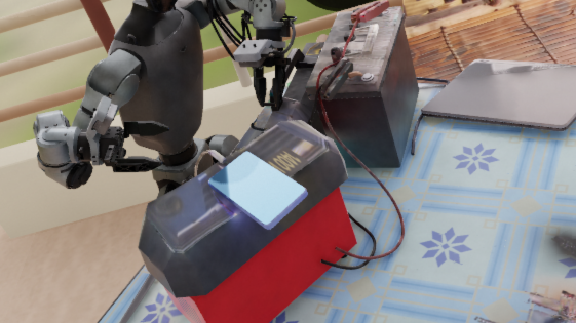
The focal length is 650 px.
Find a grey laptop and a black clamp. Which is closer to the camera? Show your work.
Grey laptop: pixel (507, 105), depth ≈ 130.1 cm
Black clamp: pixel (337, 79), depth ≈ 115.1 cm
Compare the depths: 115.1 < 130.1
Closer to the camera: black clamp
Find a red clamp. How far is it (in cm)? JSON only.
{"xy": [368, 10], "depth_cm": 125.5}
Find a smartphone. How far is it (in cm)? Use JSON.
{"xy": [273, 187], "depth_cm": 95.0}
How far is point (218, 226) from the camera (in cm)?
93.0
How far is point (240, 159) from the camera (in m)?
1.036
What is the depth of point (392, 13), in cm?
130.7
